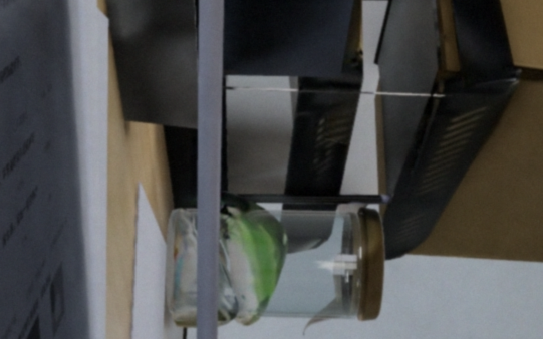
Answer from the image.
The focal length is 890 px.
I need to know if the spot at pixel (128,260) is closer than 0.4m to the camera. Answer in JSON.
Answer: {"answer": false}
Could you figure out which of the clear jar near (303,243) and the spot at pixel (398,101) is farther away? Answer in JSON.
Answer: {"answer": "spot at pixel (398,101)"}
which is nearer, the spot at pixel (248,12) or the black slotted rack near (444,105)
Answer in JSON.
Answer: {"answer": "spot at pixel (248,12)"}
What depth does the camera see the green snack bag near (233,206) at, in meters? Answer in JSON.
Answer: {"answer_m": 0.810}
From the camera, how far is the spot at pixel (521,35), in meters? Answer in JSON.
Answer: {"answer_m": 0.727}
